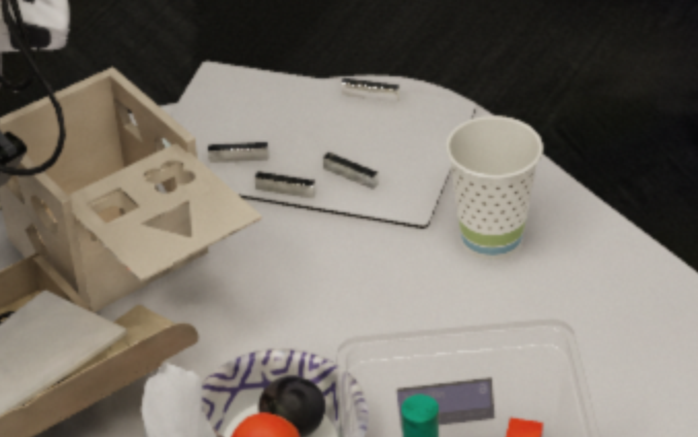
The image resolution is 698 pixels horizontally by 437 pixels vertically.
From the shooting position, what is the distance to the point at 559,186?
5.815 ft

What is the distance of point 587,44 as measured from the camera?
3.249 metres

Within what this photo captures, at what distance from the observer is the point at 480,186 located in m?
1.623

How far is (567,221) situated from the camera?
1733mm

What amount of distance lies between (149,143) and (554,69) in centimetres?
161.8

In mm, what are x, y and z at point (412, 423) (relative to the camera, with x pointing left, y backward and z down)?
(-51, -1427, 164)

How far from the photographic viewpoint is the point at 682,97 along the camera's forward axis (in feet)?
10.245

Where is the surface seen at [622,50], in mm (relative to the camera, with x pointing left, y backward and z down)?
(-496, -3232, -304)

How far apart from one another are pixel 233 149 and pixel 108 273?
223 mm

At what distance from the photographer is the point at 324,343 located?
1620 millimetres

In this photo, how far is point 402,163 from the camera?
1798 mm

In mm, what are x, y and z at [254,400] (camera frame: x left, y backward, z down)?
(83, -1561, 160)

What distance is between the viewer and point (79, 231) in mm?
1591

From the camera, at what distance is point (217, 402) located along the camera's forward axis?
1.533 m

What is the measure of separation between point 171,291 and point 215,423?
0.191 meters

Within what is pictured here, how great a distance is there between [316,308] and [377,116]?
0.283 meters

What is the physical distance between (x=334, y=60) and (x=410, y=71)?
14.2cm
